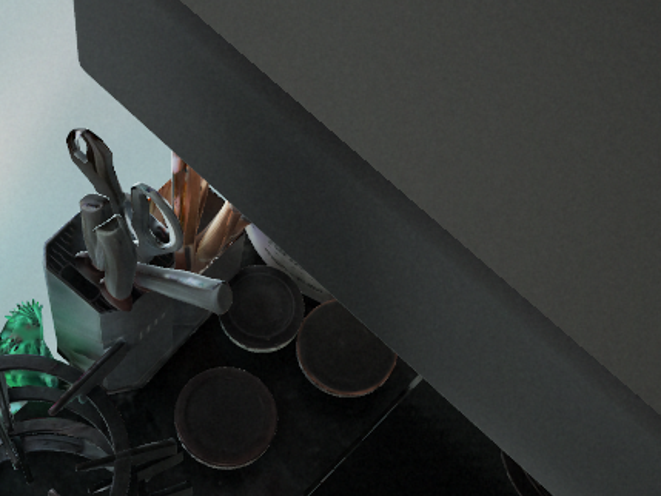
The dark round disc near (228, 428) width?
1) 14.3 cm 2) 25.8 cm 3) 4.4 cm 4) 7.9 cm
Answer: 4
Tell me which of the dark grey utensil near (105, 185) and the dark round disc near (228, 428) is more distant from the lens.
1) the dark round disc 2) the dark grey utensil
Answer: 1
